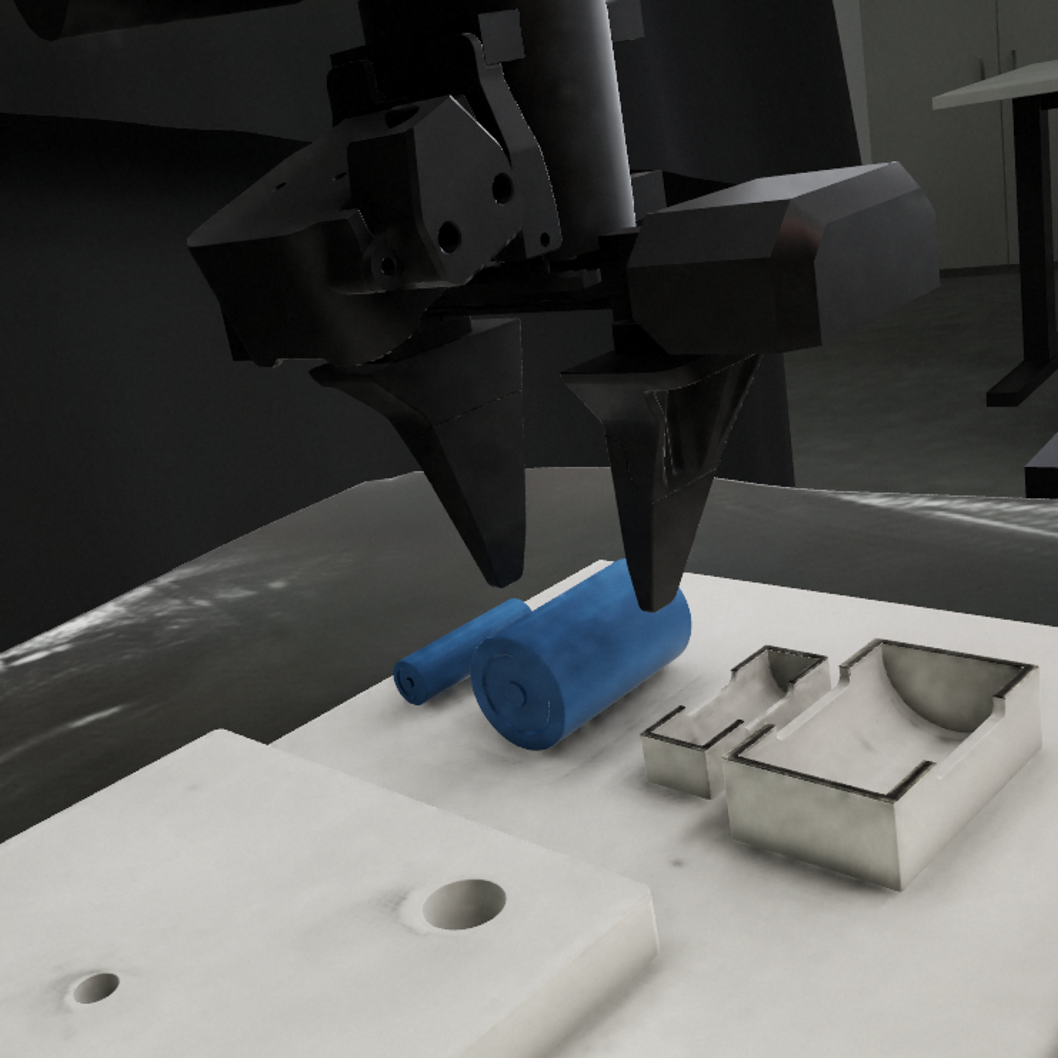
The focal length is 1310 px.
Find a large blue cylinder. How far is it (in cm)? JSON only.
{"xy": [604, 657], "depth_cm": 33.9}
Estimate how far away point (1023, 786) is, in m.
0.285
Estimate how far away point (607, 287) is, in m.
0.304
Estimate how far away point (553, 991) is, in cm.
23.4
